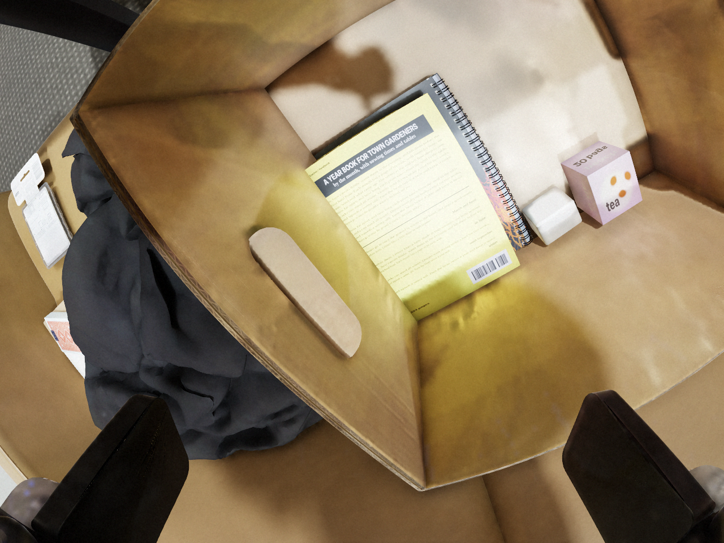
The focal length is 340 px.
How far does the camera sit from the yellow book at <384, 207> (m)?
Answer:
Roughly 0.328 metres.
the depth at the surface at <75, 205> (m)?
Answer:
Roughly 0.376 metres.
What's the depth to the blister pack at <48, 221> (m)?
Answer:
Roughly 0.359 metres.
Give the 3D distance separating the surface at <75, 205> and the blister pack at <48, 221>. Answer in m.
Answer:
Roughly 0.058 metres.
Can you measure the surface at <604, 110> to the small white block at <553, 212> (m)?
Answer:
Roughly 0.147 metres.
i need the depth for the surface at <604, 110>
Answer in m.
Answer:
Roughly 0.287 metres.
Give the 3D distance separating the yellow book at <384, 207> and the surface at <339, 261>. Answer in m.
Answer:
Roughly 0.081 metres.
Please estimate how far the surface at <394, 49> lies from the surface at <489, 138>. Answer in m.
Answer:
Roughly 0.135 metres.
